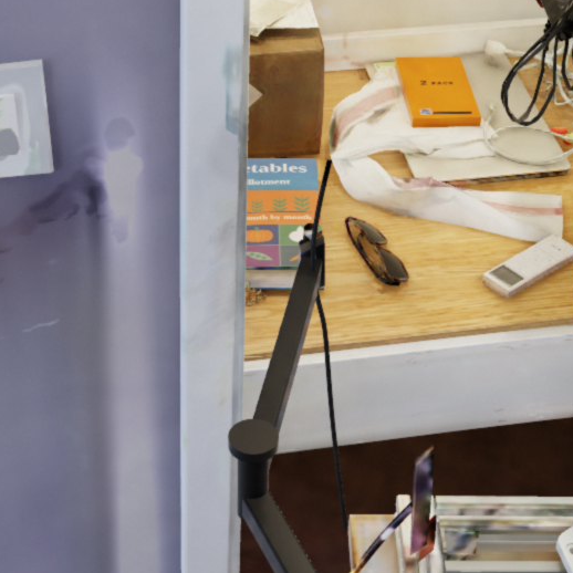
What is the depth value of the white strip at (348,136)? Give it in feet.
6.7
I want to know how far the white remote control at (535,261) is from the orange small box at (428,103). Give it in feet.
1.1
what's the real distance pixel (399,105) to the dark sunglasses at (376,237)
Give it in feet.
1.0
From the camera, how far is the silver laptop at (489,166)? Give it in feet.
6.7
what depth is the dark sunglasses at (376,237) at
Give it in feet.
6.3
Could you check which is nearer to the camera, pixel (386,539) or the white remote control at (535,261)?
pixel (386,539)
